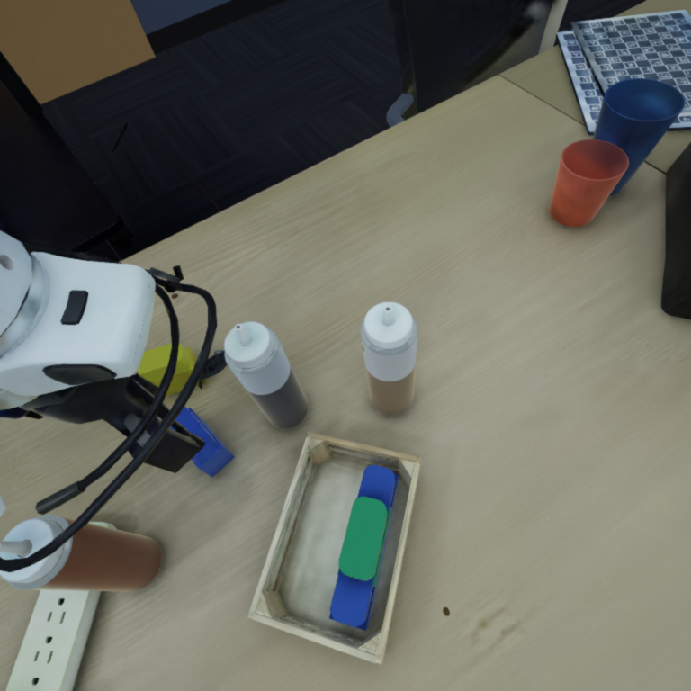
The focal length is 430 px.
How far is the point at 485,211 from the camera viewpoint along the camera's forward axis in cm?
61.4

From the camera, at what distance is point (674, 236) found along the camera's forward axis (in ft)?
1.752

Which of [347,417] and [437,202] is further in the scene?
[437,202]

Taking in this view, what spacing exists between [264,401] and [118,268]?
20.0 centimetres

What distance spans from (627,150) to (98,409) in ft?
2.064

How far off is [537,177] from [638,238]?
164mm

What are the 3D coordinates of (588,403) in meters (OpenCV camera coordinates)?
(0.258, 0.062, 0.460)

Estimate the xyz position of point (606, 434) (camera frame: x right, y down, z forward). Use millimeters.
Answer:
(266, 90, 442)

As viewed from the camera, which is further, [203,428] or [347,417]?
[347,417]

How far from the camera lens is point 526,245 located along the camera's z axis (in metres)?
0.576

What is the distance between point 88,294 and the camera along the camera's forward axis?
0.777 ft

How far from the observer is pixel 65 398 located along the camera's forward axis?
0.268 metres

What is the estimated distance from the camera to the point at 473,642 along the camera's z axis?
0.368 metres

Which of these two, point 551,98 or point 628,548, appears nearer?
point 628,548

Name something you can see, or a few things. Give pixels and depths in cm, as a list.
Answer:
- calibration board (576,61): 76.0 cm
- squeeze bottle (85,570): 32.4 cm
- orange cup (584,198): 53.2 cm
- green toy block (371,521): 34.9 cm
- blue cup (632,113): 56.0 cm

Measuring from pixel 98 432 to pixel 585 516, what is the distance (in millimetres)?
526

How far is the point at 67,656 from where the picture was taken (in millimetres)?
373

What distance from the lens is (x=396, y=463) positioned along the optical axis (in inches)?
16.39
